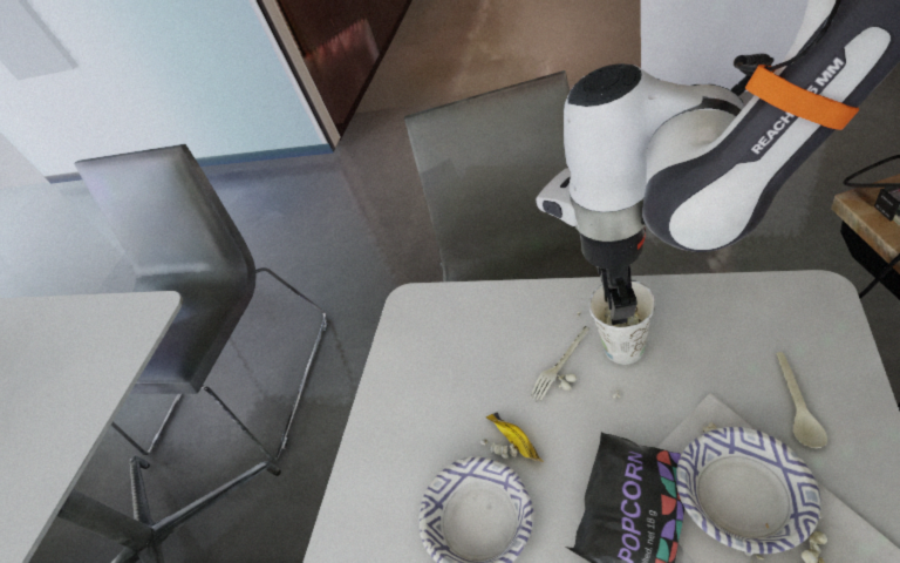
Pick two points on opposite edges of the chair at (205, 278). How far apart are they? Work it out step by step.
True span: about 73.9 cm
Edge pixels: (186, 145), (225, 411)
Span in the image = sqrt((225 - 186)^2 + (411 - 145)^2) = 269 px
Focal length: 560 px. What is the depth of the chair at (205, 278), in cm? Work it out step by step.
Depth = focal length * true span / span in the image = 560 * 73.9 / 269 = 153.8 cm
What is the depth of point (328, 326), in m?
2.085
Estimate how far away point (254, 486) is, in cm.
172.6
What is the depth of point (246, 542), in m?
1.614
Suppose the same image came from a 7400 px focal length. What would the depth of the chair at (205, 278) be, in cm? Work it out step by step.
Depth = focal length * true span / span in the image = 7400 * 73.9 / 269 = 2032.9 cm
